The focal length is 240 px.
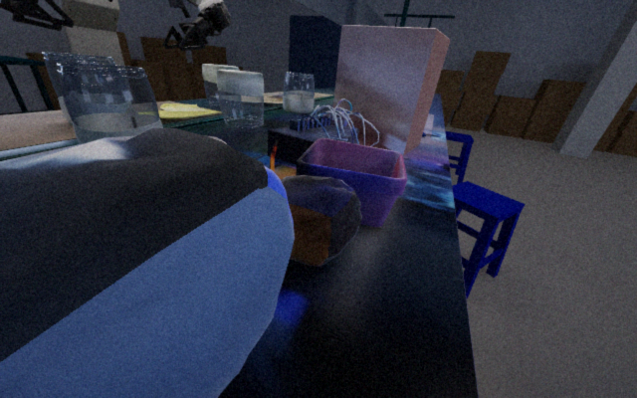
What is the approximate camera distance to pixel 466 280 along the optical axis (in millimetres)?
1179

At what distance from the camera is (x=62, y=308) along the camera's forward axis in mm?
65

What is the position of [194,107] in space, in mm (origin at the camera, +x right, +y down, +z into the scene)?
(-534, -392, 1044)

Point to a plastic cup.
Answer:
(237, 87)

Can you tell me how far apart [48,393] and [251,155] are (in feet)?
2.030

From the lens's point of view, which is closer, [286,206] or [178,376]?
[178,376]

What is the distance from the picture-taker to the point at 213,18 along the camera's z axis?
34.28 inches

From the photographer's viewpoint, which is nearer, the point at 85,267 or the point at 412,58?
the point at 85,267

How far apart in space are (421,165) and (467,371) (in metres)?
0.574

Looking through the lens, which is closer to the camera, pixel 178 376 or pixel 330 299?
pixel 178 376

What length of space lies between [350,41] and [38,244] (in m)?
0.801

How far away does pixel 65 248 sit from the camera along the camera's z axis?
0.074 metres

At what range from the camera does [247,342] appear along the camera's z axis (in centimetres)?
14.3

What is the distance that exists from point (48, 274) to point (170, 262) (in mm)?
29

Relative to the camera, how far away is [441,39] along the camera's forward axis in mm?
671

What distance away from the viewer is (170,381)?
89mm

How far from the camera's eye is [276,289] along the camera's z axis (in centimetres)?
15.7

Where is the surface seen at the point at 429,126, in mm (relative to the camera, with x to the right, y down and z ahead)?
(583, -379, 1273)
